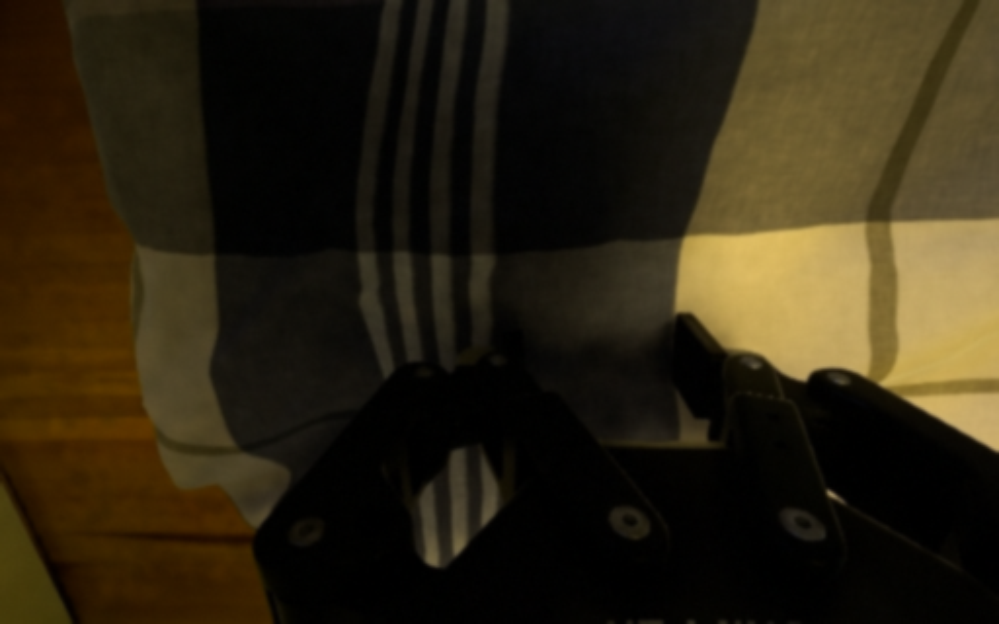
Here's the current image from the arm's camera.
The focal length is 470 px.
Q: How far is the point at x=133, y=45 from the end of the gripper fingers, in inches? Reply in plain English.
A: Right now, the point at x=133, y=45 is 6.9 in from the gripper tips.
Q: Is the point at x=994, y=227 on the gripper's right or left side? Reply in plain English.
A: To line up with the point at x=994, y=227, the gripper must shift right.
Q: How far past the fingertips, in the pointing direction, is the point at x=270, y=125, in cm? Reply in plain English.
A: Moving straight along its axis, the tool tip reaches the level of the point at x=270, y=125 after 0.5 cm.
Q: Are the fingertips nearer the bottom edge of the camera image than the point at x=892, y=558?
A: No.
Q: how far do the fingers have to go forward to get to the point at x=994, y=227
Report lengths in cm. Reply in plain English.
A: Only counting the approach direction, the point at x=994, y=227 is forward of the fingertip plane by 0.9 cm.
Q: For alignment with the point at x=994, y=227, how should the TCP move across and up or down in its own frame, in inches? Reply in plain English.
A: The alignment correction needed for the point at x=994, y=227 in the gripper's frame is 5.4 in right and 1.3 in up.
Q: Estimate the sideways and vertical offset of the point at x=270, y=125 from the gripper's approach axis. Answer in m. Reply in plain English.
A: The alignment correction needed for the point at x=270, y=125 in the gripper's frame is 0.104 m left and 0.066 m up.
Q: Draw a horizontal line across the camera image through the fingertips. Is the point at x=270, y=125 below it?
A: No.
